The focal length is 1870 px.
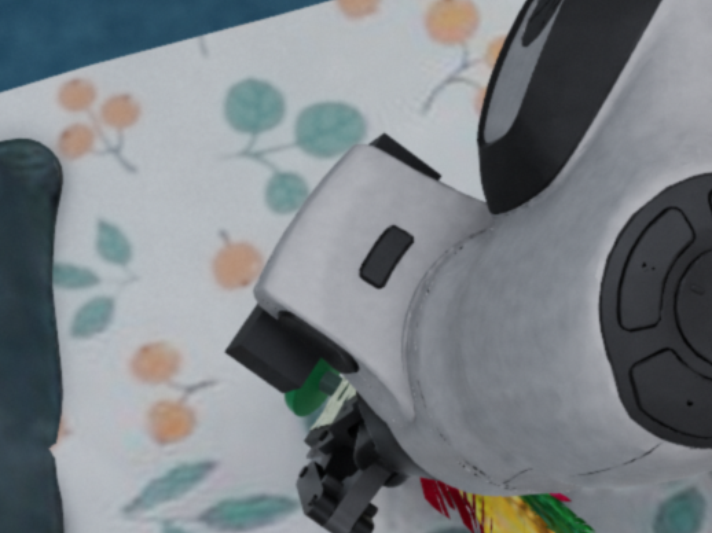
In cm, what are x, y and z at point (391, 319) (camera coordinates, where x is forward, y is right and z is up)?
(59.9, 1.1, -1.7)

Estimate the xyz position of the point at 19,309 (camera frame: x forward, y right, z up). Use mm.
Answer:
(859, -154, -20)

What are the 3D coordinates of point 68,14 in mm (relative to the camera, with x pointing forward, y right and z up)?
(910, -139, 122)

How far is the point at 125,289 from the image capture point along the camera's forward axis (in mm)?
868

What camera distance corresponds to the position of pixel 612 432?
0.487 m

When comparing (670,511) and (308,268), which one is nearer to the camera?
(308,268)

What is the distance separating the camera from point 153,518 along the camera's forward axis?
0.836 meters

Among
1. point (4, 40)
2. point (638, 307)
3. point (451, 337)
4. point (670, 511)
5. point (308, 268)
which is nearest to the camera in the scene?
point (638, 307)

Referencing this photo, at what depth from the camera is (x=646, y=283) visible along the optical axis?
0.470 m

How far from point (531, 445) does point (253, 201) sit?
0.376 metres

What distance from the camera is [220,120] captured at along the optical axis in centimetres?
89.3

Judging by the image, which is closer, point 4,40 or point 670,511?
point 670,511

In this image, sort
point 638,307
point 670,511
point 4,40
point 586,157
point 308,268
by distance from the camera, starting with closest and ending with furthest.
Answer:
point 638,307
point 586,157
point 308,268
point 670,511
point 4,40

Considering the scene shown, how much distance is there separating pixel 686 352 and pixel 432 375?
0.120 meters

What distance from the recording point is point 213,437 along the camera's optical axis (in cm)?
84.7

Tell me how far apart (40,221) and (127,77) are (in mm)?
84

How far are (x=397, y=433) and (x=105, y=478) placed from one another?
0.257 meters

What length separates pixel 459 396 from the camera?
0.565 metres

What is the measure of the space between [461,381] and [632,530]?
0.303 meters

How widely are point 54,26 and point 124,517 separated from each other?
24.2cm

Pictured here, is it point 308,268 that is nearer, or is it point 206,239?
point 308,268

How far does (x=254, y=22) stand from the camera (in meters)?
0.908

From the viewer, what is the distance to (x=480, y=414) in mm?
545
